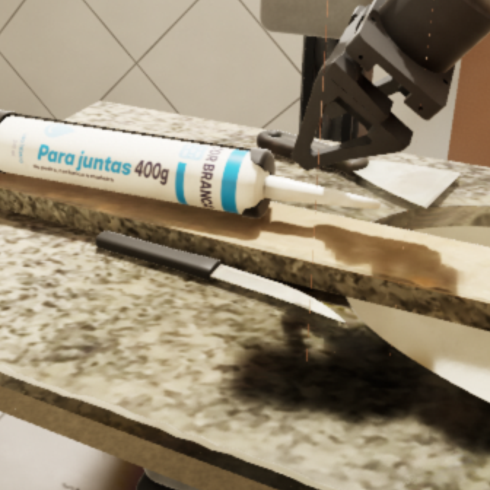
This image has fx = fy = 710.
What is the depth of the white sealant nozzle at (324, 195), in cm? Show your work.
Physical size: about 8.3 cm
Opposite edges: (265, 186), (380, 205)
Size in pixels = sqrt((380 - 265)^2 + (205 - 186)^2) = 117 px
Depth = focal length * physical size / size in pixels = 710 * 8.3 / 117 = 50.4 cm
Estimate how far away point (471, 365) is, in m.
0.609
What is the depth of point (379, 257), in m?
0.487
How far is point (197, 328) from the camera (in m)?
0.451
